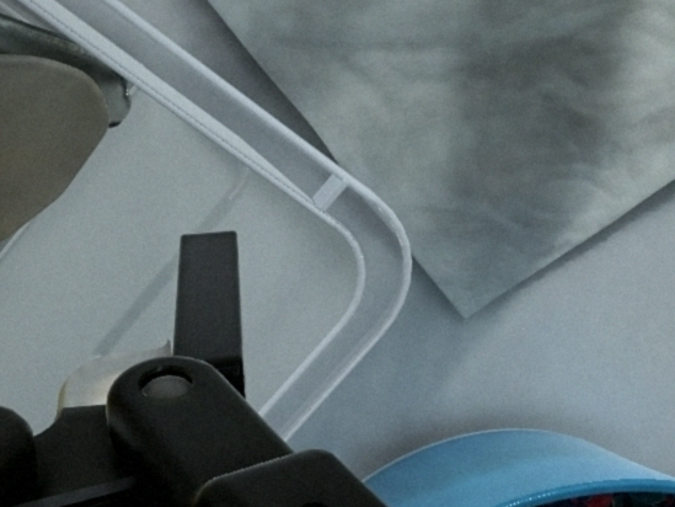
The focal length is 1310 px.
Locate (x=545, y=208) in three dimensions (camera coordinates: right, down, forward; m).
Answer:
(0.055, -0.012, 0.350)

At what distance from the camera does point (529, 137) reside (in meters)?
0.338

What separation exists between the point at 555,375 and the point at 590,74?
0.095m

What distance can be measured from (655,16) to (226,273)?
0.212 m

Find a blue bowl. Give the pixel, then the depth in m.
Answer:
(434, 495), 0.337 m

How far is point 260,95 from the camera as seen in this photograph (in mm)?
319

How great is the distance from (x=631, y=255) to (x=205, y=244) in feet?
0.769

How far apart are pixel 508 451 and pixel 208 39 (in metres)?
0.138

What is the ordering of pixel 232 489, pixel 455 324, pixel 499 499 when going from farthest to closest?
1. pixel 455 324
2. pixel 499 499
3. pixel 232 489

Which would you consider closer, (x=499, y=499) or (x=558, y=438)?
(x=499, y=499)

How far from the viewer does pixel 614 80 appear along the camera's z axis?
0.336m

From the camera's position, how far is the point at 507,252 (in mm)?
354

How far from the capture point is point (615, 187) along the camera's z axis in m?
0.351

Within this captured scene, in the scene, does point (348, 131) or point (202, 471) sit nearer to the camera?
point (202, 471)

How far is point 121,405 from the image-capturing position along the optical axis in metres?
0.119

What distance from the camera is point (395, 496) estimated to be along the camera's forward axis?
1.147ft

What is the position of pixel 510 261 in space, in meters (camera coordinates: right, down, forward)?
(0.047, 0.002, 0.356)

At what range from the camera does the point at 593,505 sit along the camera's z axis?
1.178 feet
